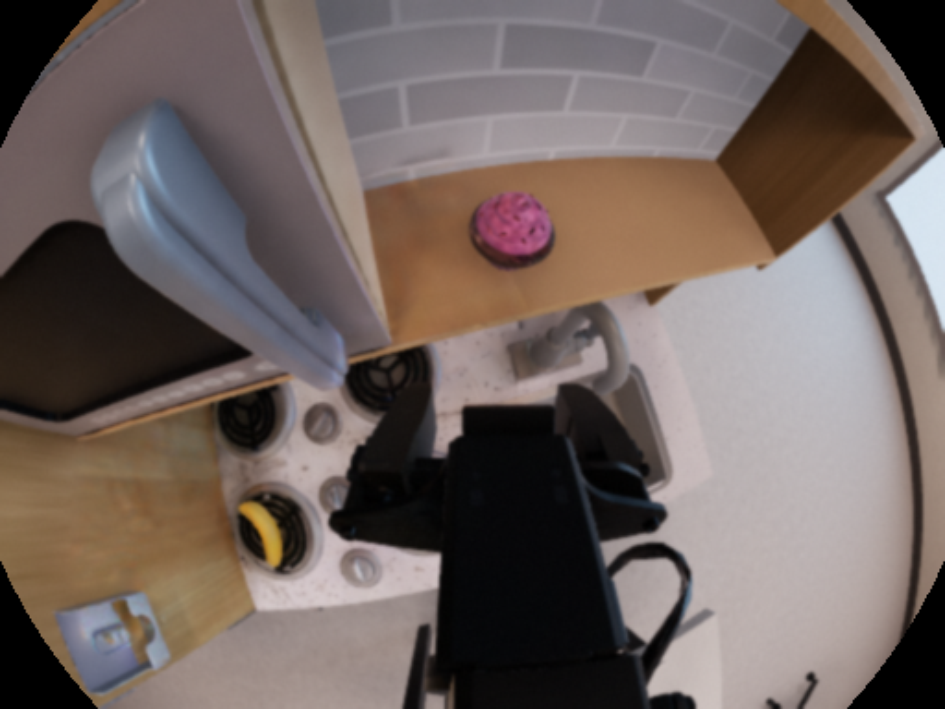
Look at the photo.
From the fingertips, how far forward (along the gripper axis) is the pink cupcake?
Answer: 0.071 m
Which horizontal and vertical shift centers the end effector on the yellow banana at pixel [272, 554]?
Answer: 0.248 m to the left, then 0.281 m down
find the forward offset of the tap spout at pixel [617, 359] from the fingertips along the gripper's axis
Answer: 0.114 m
